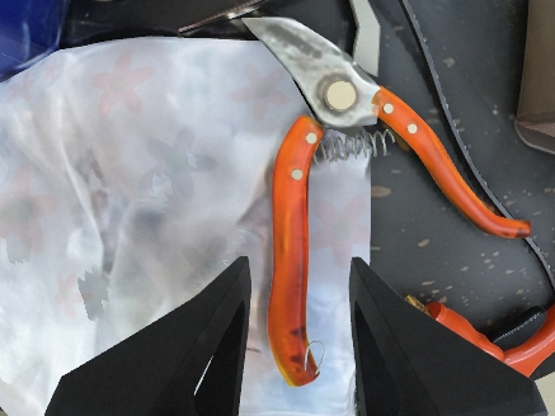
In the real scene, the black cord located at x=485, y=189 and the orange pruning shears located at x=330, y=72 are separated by 108 mm, point to point.
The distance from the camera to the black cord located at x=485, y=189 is 168 mm.
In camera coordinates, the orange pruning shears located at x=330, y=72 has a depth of 152 mm.
